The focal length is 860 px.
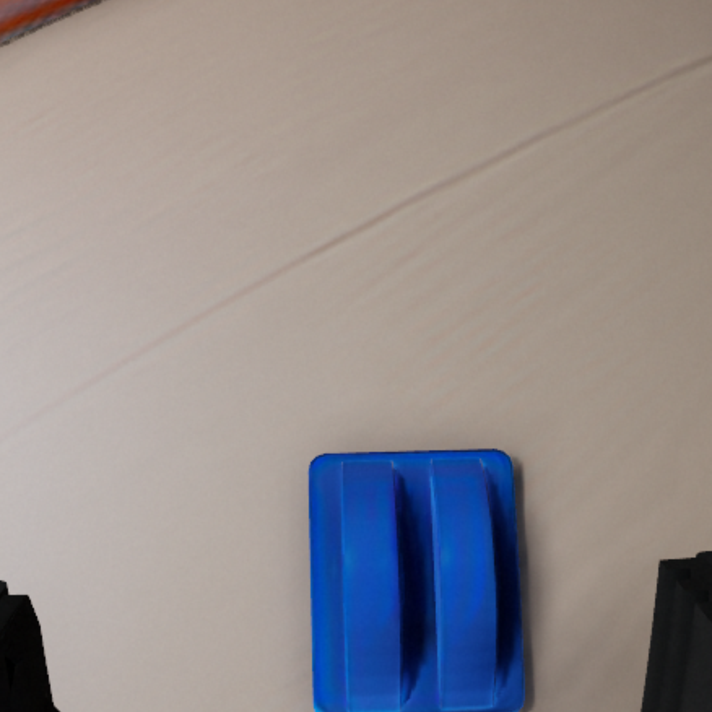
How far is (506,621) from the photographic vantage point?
0.134 meters

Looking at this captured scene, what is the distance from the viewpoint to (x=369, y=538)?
0.429 ft

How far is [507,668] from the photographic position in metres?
0.132

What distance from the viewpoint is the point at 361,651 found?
4.96 inches

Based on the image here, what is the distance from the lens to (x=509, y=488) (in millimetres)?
142

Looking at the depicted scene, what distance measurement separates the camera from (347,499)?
5.33 inches

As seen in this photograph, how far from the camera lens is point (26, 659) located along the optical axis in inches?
2.44

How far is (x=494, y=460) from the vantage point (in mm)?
144
